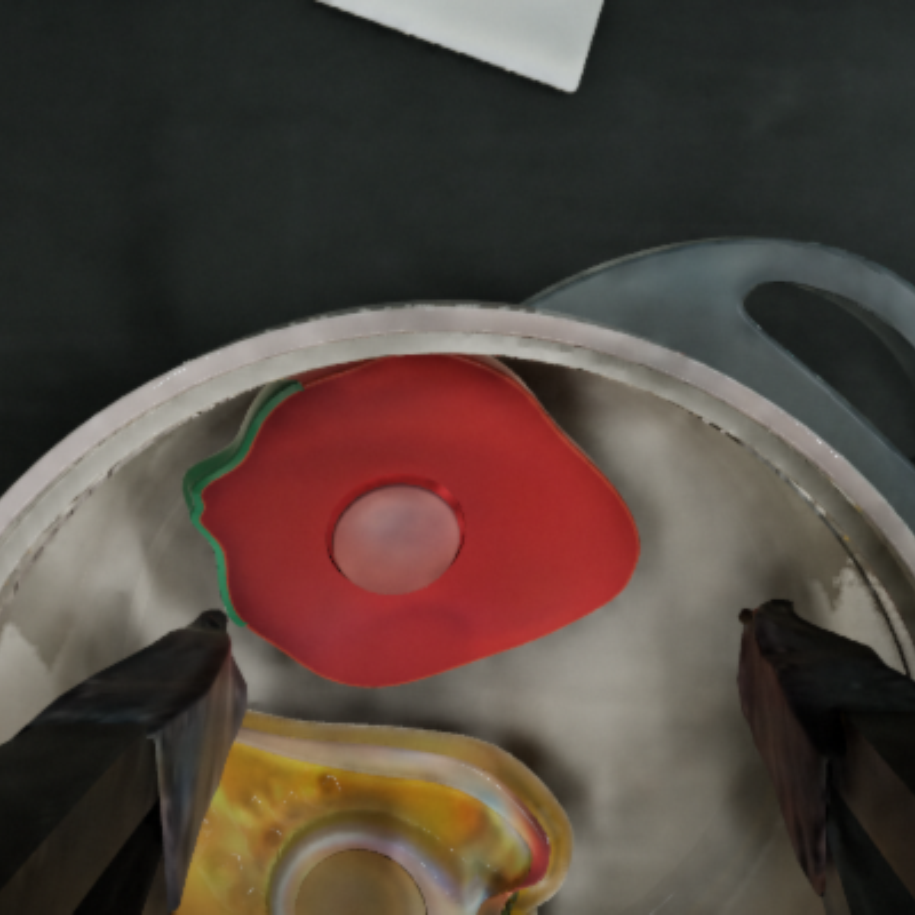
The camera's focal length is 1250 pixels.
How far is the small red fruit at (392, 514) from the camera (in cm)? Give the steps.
Actual span ≈ 4.6 cm
Edge pixels: (217, 575), (583, 448)
Span in the image = √((583 - 217)² + (575 - 448)²) = 387 px
Depth = focal length · actual span / span in the image = 1250 · 4.6 / 387 = 14.9 cm
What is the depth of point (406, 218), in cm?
17.2
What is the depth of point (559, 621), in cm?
16.1
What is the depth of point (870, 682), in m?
0.128
